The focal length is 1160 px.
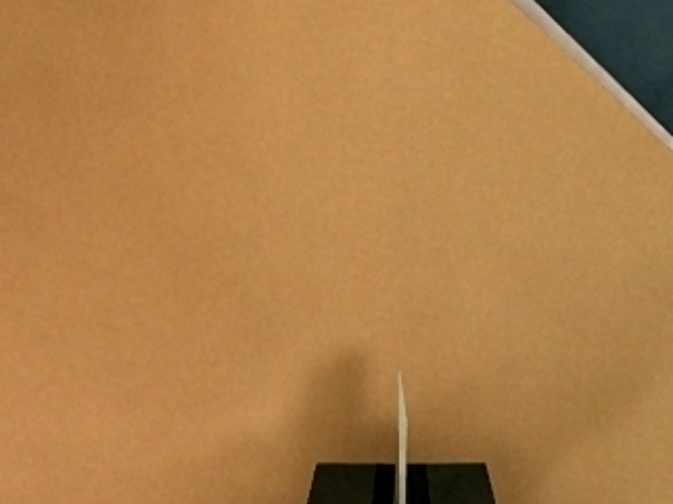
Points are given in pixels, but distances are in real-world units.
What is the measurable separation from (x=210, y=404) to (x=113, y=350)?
0.034 ft

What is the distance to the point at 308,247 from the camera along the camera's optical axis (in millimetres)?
109

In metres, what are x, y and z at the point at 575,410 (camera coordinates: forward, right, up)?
(0.117, 0.024, -0.016)

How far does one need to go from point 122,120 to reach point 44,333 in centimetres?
2.0

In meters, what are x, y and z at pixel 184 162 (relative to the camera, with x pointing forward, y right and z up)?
(0.105, -0.014, 0.008)

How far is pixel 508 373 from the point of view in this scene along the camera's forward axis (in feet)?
0.376

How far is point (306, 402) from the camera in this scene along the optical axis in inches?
4.39

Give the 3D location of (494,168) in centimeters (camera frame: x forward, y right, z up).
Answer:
(11.1, 1.5, 0.8)

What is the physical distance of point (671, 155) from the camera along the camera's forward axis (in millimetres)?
114

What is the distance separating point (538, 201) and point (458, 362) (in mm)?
18

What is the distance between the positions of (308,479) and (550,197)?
0.036 meters

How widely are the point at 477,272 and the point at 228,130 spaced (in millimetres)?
28

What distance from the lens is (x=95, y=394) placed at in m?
0.108

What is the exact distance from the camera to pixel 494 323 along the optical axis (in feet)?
0.372

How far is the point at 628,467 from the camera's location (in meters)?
0.119

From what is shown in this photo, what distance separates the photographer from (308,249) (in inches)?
4.28

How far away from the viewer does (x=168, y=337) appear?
108 mm
